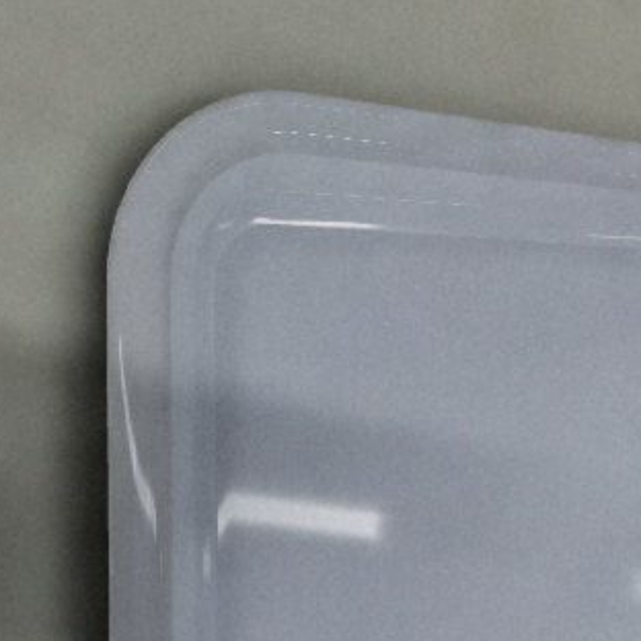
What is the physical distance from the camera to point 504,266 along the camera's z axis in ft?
0.529

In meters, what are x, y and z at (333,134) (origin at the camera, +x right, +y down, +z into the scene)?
(0.002, -0.031, 0.129)

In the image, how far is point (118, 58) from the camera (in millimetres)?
123

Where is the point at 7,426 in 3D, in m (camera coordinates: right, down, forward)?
(-0.048, 0.016, 0.111)

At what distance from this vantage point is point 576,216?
0.553 ft

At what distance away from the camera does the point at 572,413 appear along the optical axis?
0.170 metres

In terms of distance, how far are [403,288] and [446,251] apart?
0.50 inches

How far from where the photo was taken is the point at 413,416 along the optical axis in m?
0.148

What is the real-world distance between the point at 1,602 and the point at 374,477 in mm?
69

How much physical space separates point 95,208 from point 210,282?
0.87 inches

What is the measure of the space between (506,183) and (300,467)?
6.7 centimetres

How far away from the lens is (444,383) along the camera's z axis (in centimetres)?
15.2

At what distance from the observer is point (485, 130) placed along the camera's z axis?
0.480ft

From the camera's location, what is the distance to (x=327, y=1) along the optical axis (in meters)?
0.144

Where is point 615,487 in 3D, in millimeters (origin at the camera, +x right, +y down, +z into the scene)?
(64, 37, 176)

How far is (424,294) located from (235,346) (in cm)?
4.1

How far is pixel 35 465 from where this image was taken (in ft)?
0.371
